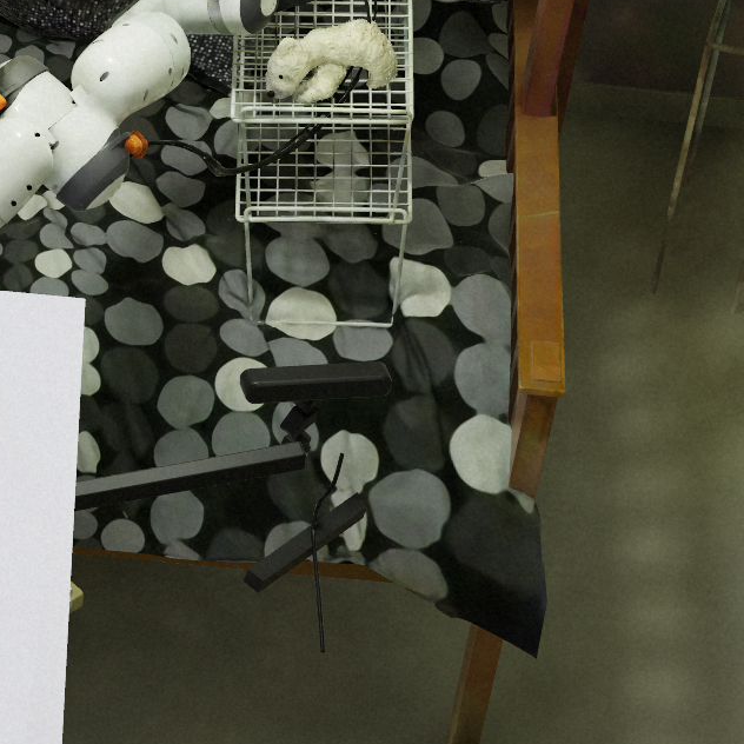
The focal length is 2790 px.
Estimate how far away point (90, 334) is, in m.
3.986
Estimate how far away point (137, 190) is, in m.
4.194
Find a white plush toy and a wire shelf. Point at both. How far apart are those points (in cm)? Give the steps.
White plush toy: at (349, 45), depth: about 381.4 cm
Wire shelf: at (397, 120), depth: about 382.2 cm
Difference in the image plane: about 12.2 cm
Depth difference = 382.2 - 381.4 = 0.8 cm
Straight-line distance = sqrt(difference in the image plane^2 + depth difference^2) = sqrt(12.2^2 + 0.8^2) = 12.2 cm
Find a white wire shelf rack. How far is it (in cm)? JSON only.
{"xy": [404, 223], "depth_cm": 395.3}
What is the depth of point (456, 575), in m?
3.985
